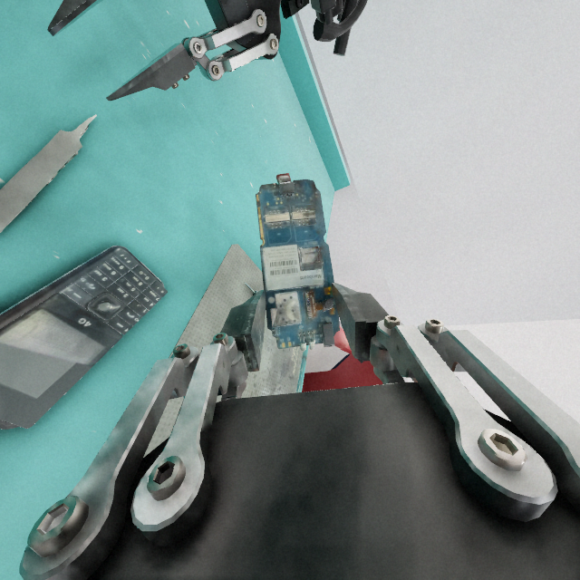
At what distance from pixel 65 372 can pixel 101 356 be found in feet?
0.06

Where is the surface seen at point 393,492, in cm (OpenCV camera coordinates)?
(1.7, 3.3, 3.4)

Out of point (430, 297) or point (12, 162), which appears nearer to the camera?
point (12, 162)

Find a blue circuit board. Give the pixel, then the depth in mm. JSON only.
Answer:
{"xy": [296, 217], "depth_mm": 146}

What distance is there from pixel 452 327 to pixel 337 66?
1620 mm

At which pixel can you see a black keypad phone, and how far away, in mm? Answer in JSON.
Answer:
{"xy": [72, 311], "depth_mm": 144}

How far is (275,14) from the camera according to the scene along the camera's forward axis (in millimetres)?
144

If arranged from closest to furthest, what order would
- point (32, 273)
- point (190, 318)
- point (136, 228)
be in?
1. point (32, 273)
2. point (136, 228)
3. point (190, 318)

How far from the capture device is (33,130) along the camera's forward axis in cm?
15.3

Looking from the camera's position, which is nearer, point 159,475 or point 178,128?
point 159,475

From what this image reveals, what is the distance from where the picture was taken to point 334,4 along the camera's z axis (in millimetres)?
114

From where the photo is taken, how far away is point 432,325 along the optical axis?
69 mm

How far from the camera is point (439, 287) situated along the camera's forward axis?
121.3 centimetres

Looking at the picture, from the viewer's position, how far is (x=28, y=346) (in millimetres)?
126

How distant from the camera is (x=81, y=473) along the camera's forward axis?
5.77 inches

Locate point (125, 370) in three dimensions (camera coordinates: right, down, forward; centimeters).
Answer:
(-14.0, 6.8, 17.7)

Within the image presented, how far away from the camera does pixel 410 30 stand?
0.53 m

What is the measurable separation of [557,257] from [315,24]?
1.42 m

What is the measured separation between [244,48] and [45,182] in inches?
6.75
